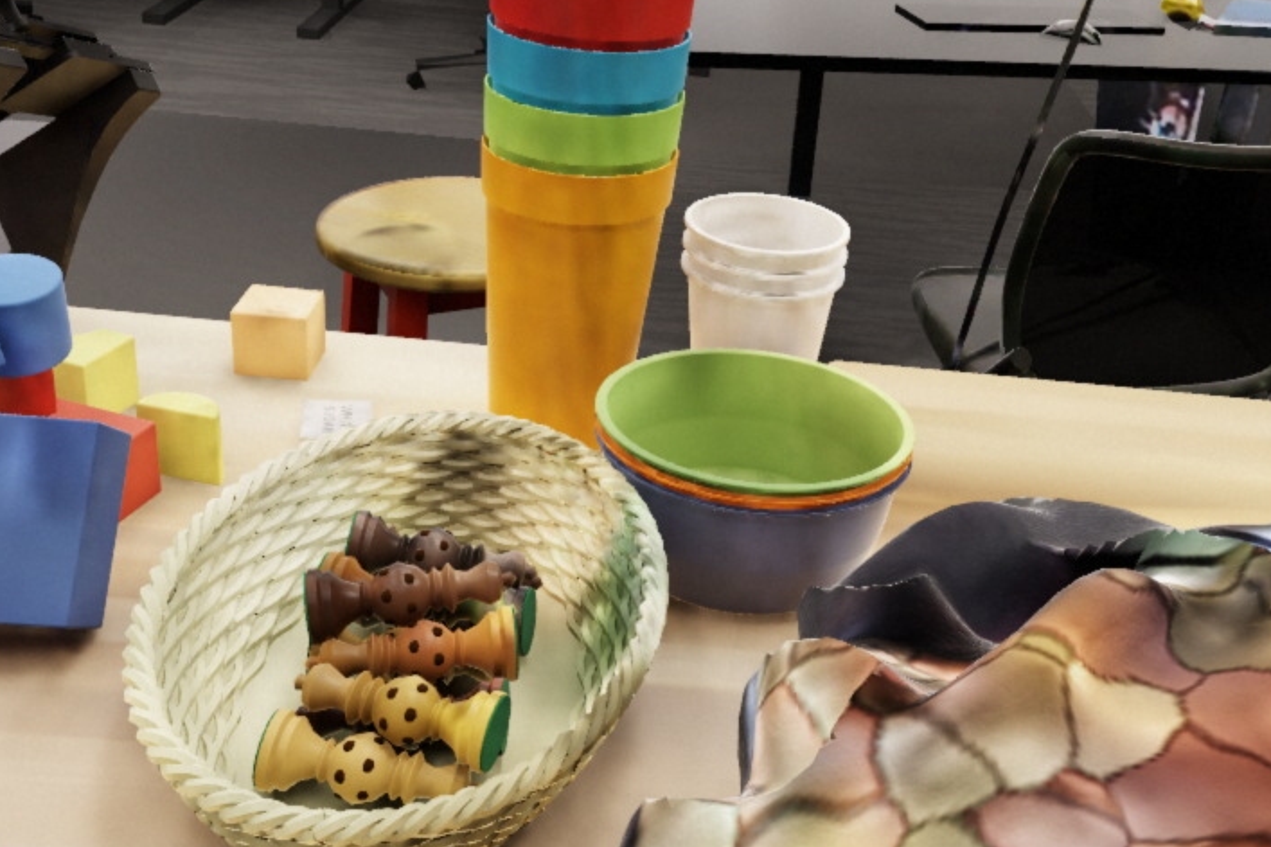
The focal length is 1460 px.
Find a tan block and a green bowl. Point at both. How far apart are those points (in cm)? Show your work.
Tan block: pixel (288, 331), depth ≈ 73.0 cm
Green bowl: pixel (684, 410), depth ≈ 67.0 cm
Gap in the image plane ≈ 20.6 cm
Depth gap = 73.0 - 67.0 = 6.0 cm
Total distance = √(gap in the image plane² + depth gap²) = √(20.6² + 6.0²) = 21.5 cm
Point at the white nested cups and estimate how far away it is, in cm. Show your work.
Pixel: (763, 299)
Opposite edges: (681, 266), (843, 282)
Apparent size = √((843 - 681)² + (282 - 266)²) = 163 px
Real size ≈ 7.9 cm
Distance = focal length · real size / apparent size = 1460 · 7.9 / 163 = 70.8 cm
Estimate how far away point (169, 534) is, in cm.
61.4
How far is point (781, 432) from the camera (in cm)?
67.9
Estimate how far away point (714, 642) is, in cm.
59.0
